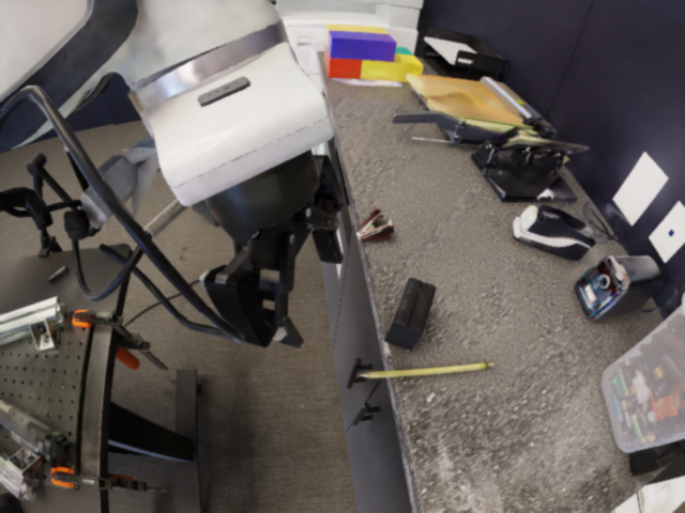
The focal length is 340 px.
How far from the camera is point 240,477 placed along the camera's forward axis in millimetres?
971

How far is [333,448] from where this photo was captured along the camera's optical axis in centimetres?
107.2

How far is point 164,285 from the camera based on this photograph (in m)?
1.415

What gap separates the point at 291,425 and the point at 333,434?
154 millimetres

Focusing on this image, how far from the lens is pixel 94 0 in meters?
0.070

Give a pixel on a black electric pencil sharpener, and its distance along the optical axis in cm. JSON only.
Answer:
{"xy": [634, 278], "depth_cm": 40.3}

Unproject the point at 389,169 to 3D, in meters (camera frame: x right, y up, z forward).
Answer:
(0.093, 0.173, 0.654)

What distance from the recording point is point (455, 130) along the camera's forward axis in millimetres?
684

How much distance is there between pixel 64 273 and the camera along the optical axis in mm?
515

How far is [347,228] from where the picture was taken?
0.790 metres

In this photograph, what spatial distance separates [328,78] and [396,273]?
0.711m

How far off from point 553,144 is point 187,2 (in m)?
0.704

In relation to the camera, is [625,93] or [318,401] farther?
[318,401]

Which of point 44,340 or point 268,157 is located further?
point 44,340

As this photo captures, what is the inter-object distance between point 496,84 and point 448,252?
0.684 meters

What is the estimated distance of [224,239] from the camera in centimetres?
160.9

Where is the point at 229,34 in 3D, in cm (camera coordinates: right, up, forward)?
(-4.7, 9.3, 11.5)

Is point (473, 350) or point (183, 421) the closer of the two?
point (473, 350)

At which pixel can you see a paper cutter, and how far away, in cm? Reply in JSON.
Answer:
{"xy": [489, 119], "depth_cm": 75.4}
